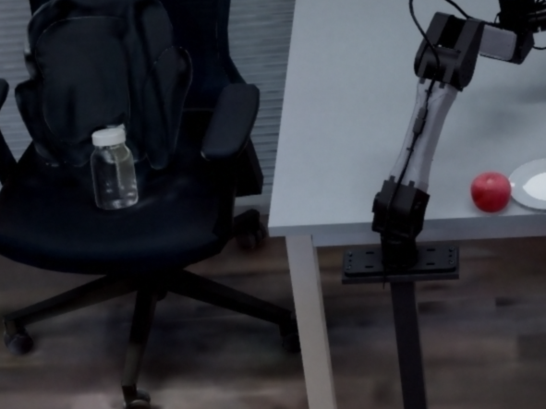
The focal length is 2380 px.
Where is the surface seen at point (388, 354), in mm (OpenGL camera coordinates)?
(253, -329, -5211)

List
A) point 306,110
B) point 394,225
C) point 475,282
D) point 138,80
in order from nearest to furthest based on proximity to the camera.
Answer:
1. point 394,225
2. point 306,110
3. point 138,80
4. point 475,282

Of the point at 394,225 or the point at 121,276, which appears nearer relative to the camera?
the point at 394,225

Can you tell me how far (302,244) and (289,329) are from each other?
2.573 feet

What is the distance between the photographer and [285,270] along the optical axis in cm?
549.0

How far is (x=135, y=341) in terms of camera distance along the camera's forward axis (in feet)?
16.909

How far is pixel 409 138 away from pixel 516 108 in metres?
0.482

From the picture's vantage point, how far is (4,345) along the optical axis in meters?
5.386

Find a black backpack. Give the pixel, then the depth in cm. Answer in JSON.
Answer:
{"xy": [108, 80], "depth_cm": 505.0}

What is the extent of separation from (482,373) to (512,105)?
2.446ft

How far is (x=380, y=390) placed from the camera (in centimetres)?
512.0

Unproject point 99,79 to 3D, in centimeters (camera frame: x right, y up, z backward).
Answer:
(-36.7, 26.4, -505.7)

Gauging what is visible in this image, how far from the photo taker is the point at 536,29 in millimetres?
4466

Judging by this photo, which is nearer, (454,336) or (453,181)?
(453,181)

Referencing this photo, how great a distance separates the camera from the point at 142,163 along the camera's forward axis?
515.3 centimetres

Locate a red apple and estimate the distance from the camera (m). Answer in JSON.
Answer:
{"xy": [496, 195], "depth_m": 4.333}

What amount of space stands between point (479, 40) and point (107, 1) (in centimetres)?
108.3

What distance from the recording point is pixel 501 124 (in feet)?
15.056

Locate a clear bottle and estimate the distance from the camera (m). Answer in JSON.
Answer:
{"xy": [106, 166], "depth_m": 5.005}

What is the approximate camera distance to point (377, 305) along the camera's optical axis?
5.352 metres
